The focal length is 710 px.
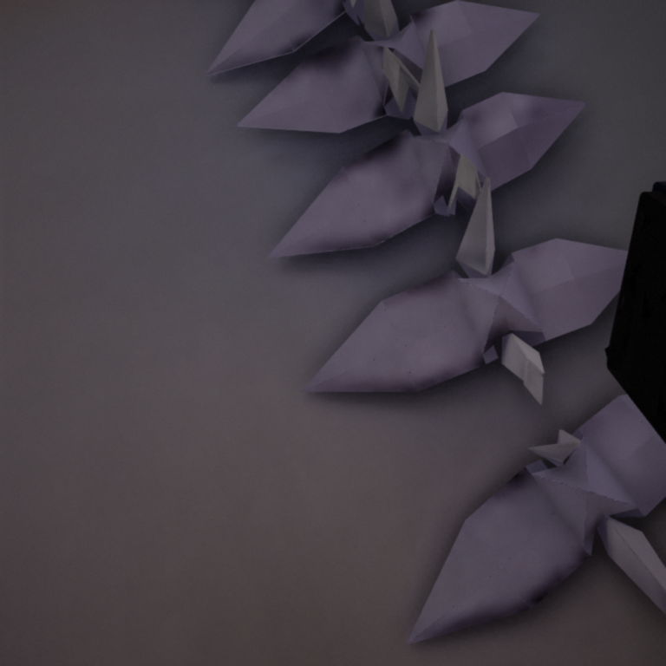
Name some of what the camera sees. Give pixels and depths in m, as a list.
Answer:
- paper crane [629, 480]: 0.148 m

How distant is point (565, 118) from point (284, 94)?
0.228 ft

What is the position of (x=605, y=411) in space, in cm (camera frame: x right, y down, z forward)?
(5.8, 1.7, 15.3)

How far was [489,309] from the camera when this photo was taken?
156 millimetres

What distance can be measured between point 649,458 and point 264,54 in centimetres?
13.8

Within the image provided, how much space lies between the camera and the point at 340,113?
17.8cm

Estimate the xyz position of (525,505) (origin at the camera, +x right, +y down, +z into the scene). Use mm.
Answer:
(41, 36, 150)

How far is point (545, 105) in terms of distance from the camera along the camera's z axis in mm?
172

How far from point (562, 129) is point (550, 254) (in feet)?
0.106

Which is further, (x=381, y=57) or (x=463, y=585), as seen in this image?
(x=381, y=57)

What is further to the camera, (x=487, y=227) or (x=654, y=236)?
(x=487, y=227)

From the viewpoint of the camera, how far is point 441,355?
161 mm

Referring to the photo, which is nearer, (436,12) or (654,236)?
(654,236)

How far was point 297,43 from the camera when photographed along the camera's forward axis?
0.188m

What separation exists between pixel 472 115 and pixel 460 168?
3.8 centimetres

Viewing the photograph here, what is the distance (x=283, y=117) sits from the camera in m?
0.180

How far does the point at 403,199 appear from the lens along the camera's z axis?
0.171 meters

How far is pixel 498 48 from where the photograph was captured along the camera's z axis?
17.7 cm
